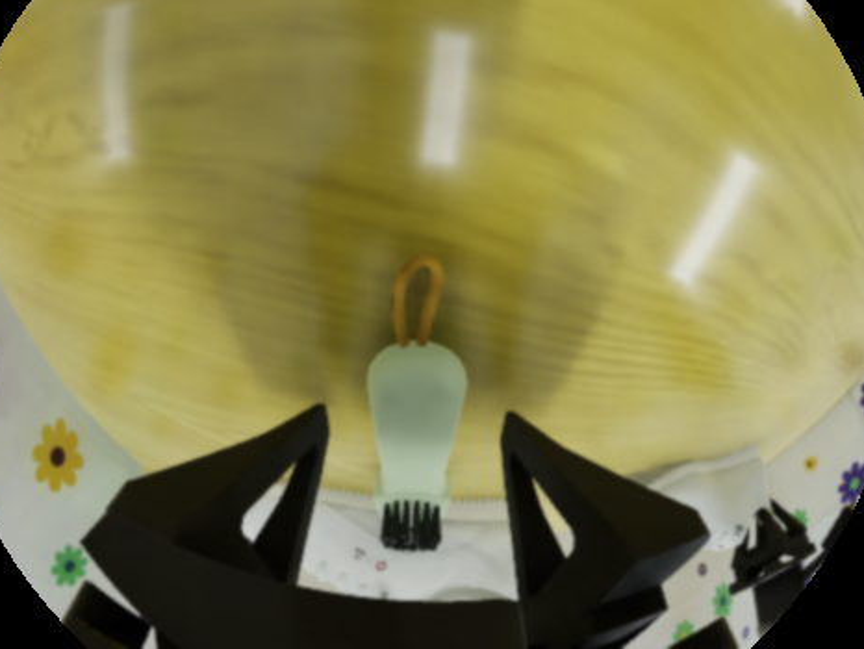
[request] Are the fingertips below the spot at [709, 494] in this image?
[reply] No.
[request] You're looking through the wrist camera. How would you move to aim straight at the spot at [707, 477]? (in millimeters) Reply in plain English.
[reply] The end effector points straight at the spot at [707, 477] after shifting 247 mm right and 128 mm down.
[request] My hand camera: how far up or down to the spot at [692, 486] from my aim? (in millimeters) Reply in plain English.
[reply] The vertical component of the spot at [692, 486]'s offset from the gripper axis, in the wrist image, is 115 mm down.
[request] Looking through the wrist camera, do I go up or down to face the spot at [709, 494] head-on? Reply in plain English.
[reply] To point right at the spot at [709, 494], the image-frame shift for the gripper is down.
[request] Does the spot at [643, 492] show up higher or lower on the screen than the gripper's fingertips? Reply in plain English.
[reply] The spot at [643, 492] is lower in the photo.
